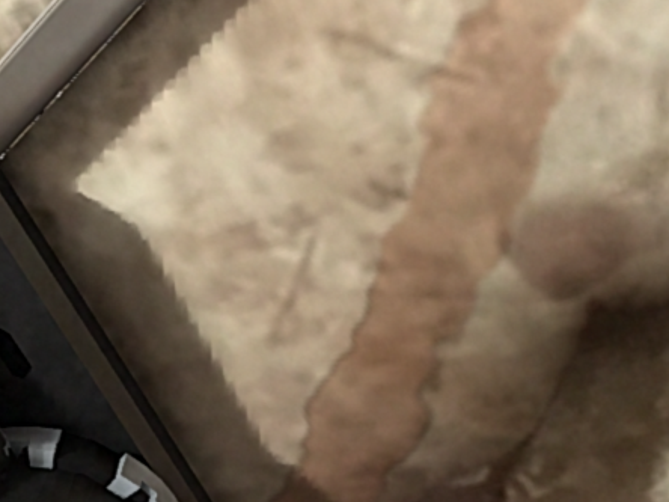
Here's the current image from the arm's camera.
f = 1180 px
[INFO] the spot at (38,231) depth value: 29.4 centimetres.
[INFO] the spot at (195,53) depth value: 26.6 centimetres.
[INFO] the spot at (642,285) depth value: 29.5 centimetres.
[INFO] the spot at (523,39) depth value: 26.0 centimetres.
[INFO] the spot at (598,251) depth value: 29.0 centimetres.
